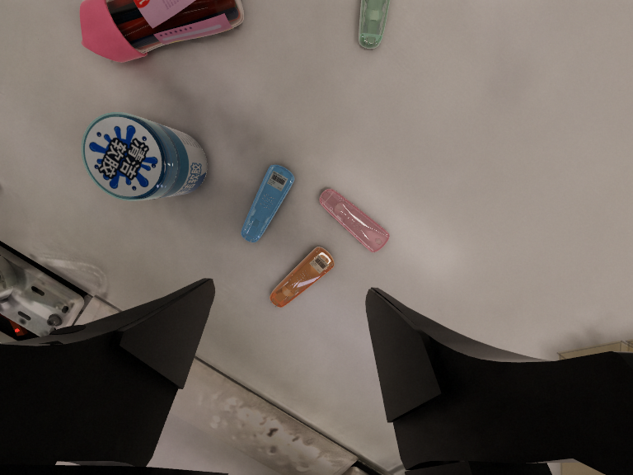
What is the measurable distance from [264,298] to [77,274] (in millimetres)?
221

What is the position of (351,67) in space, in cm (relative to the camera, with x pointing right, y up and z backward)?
(3.4, 16.5, -24.3)

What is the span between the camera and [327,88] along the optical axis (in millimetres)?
247

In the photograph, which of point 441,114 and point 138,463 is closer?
point 138,463

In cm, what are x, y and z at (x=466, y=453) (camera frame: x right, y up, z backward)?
(3.9, -5.6, -6.5)

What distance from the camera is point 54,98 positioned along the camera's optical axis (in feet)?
0.825

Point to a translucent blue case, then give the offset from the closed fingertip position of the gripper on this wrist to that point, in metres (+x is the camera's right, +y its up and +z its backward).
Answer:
[278, 189], offset (-0.025, 0.073, -0.117)

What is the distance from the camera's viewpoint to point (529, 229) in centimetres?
27.8

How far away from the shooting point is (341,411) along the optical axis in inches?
13.32

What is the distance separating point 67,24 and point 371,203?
13.33 inches

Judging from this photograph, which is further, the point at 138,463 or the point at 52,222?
the point at 52,222

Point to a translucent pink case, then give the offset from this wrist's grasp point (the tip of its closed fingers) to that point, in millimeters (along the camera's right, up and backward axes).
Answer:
(357, 218), offset (57, 44, -123)

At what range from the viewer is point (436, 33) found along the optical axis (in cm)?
23.6

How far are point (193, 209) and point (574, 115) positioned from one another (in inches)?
15.90

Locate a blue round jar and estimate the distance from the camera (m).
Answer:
[188,147], 0.228 m

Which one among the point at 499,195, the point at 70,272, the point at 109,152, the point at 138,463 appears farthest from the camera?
the point at 70,272

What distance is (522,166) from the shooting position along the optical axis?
0.862 feet

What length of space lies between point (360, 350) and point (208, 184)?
26.7 cm

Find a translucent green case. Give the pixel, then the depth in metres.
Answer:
(375, 23), 0.224 metres

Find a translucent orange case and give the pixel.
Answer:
[315,268]

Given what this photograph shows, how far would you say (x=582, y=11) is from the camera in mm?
231

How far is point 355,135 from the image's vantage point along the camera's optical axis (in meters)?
0.257
